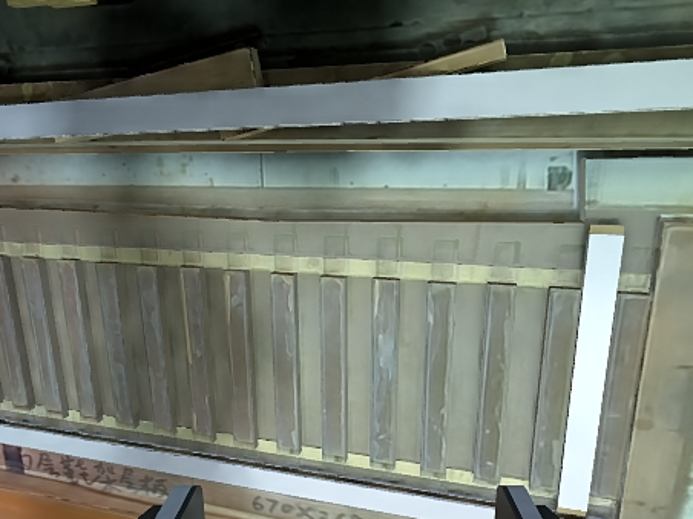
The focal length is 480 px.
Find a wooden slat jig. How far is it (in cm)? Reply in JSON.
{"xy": [486, 334], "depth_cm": 38.6}
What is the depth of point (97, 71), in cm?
39.9
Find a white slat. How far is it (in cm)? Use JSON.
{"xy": [597, 296], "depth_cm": 35.6}
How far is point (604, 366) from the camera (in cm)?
36.6
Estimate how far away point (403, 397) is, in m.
0.429
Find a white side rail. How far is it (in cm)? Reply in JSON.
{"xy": [264, 103], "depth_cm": 30.4}
